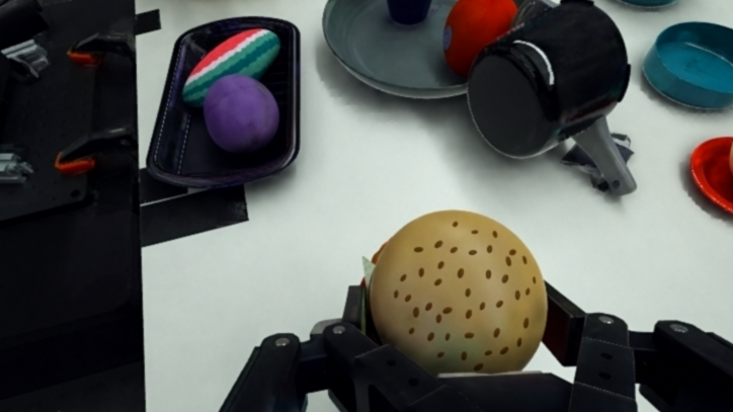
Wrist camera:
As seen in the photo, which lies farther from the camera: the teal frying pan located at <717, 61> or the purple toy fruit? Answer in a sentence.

The teal frying pan is more distant.

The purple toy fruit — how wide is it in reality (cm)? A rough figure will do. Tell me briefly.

Around 7 centimetres across.

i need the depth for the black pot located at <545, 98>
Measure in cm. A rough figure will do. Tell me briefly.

27 centimetres from the camera.

